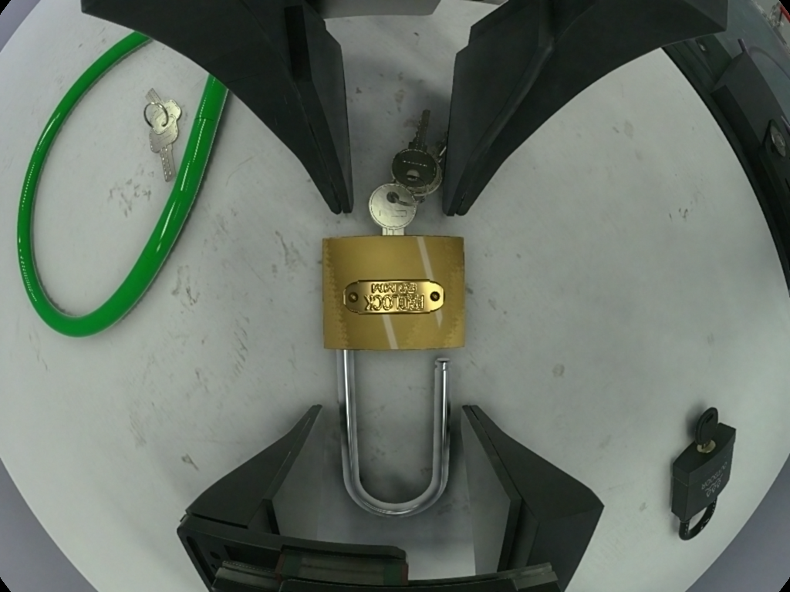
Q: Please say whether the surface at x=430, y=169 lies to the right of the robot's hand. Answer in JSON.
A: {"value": true}
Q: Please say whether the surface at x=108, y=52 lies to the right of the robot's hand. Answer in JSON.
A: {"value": false}
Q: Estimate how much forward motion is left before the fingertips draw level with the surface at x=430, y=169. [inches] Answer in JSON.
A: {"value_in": 0.4}
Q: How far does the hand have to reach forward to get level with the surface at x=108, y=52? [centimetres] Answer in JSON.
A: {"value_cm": 0.9}
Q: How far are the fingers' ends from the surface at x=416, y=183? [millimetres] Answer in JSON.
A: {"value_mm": 113}
